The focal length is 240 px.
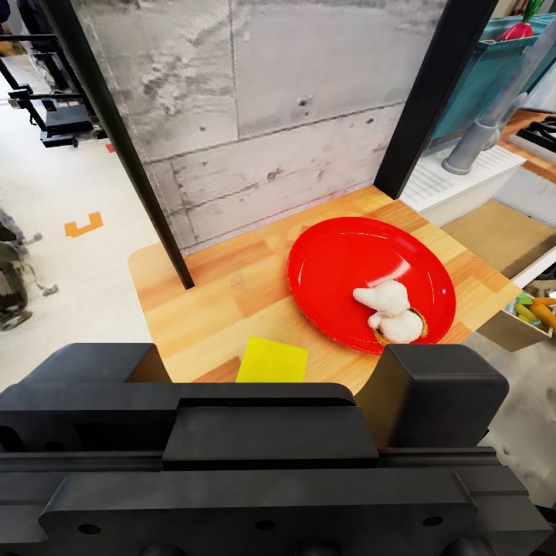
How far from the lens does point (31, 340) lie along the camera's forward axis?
804mm

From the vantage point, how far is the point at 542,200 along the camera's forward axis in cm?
47.7

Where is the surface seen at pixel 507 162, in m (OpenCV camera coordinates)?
(0.442, -0.222, 0.461)

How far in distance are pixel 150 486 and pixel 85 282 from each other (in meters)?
1.176

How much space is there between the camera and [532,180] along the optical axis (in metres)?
0.477

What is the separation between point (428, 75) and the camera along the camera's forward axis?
27.5 centimetres

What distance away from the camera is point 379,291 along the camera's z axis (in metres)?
0.228

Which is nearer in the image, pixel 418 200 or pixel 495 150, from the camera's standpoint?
pixel 418 200

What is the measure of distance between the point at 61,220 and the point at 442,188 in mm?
1491

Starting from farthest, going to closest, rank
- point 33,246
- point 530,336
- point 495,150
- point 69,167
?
point 69,167
point 33,246
point 530,336
point 495,150

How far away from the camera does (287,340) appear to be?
241 millimetres

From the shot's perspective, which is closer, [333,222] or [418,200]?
[333,222]

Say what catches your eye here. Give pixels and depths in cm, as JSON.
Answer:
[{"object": "grey tap", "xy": [510, 86], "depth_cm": 33.5}, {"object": "white plush toy", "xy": [406, 319], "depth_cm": 22.3}]

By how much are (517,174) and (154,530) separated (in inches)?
28.63

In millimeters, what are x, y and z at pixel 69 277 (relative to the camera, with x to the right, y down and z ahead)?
(-826, -2, 950)

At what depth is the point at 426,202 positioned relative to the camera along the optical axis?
0.379 metres

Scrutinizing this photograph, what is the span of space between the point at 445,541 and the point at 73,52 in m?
0.199

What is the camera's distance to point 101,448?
4.3 cm
